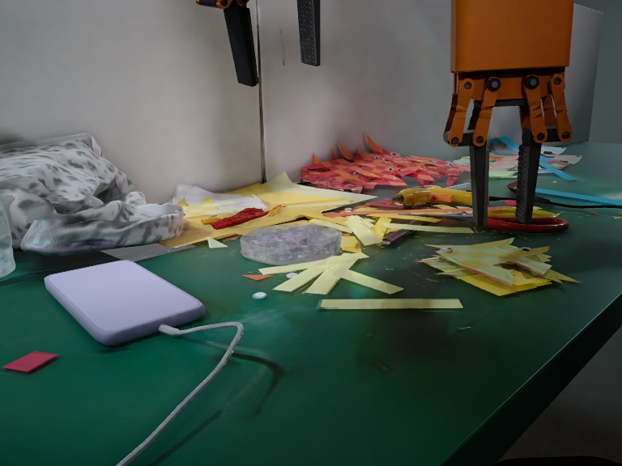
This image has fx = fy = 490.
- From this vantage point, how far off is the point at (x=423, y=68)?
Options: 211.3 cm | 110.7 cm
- 110.7 cm
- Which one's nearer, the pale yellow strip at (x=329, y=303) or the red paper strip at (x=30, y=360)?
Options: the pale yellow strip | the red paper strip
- the red paper strip
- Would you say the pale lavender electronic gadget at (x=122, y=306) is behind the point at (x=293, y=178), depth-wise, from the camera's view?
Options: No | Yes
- No
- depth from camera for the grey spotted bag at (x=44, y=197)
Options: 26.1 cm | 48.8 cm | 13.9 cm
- 48.8 cm
